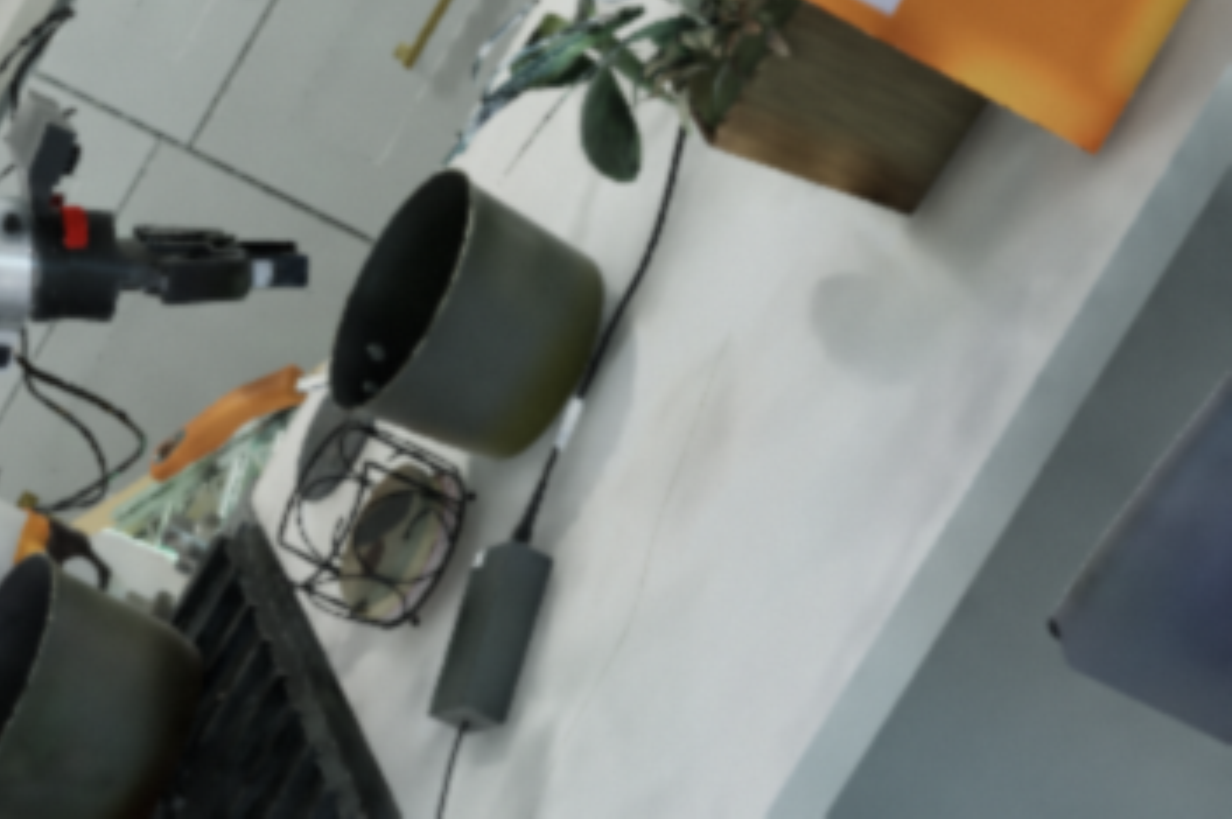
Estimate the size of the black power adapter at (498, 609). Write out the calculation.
Real span: about 11.8 cm
Opposite edges: (462, 730), (519, 542)
Span in pixels = sqrt((519 - 462)^2 + (730 - 542)^2) = 196 px
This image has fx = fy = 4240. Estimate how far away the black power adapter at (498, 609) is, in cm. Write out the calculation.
Depth = focal length * real span / span in pixels = 4240 * 11.8 / 196 = 255.3 cm
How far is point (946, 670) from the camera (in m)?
2.409
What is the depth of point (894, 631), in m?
2.190
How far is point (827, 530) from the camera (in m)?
2.288
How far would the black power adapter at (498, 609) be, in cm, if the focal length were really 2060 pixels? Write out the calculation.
Depth = focal length * real span / span in pixels = 2060 * 11.8 / 196 = 124.0 cm
